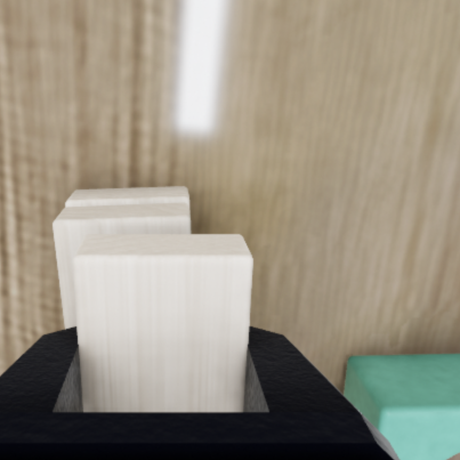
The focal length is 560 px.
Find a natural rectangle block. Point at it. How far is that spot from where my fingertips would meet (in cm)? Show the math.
Where the fingertips would meet: pixel (163, 384), depth ≈ 10.6 cm
Natural rectangle block: pixel (90, 199), depth ≈ 12.5 cm
Forward = object depth - fingertip depth = 12.5 - 10.6 = 1.9 cm
Right of the fingertips ≈ -1.6 cm
Down from the fingertips ≈ -3.9 cm
Total distance = sqrt(forward^2 + right^2 + down^2) = sqrt(1.9^2 + (-1.6)^2 + (-3.9)^2) = 4.6 cm
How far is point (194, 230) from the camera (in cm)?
14.1
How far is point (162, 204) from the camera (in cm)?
12.2
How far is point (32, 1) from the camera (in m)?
0.122
